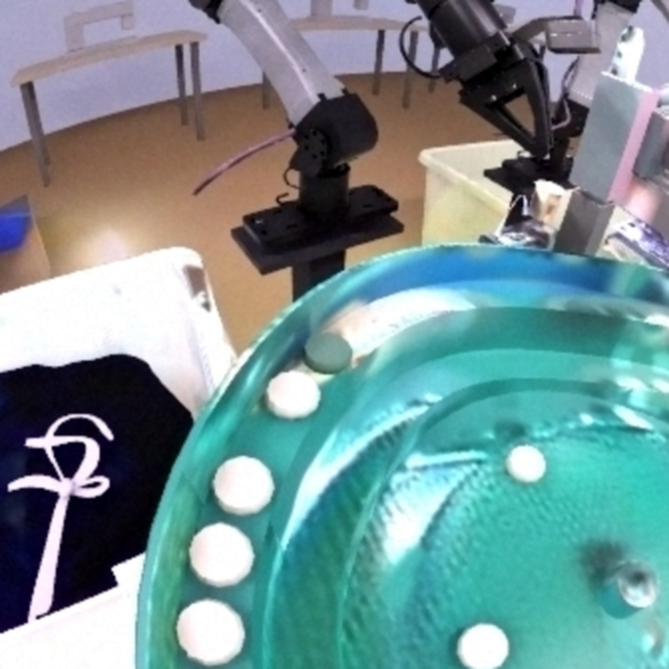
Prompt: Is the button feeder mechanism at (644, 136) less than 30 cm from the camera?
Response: Yep.

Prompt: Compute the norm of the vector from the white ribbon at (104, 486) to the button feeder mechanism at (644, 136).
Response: 74.9 cm.

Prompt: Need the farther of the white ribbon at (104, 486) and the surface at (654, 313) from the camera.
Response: The white ribbon at (104, 486).

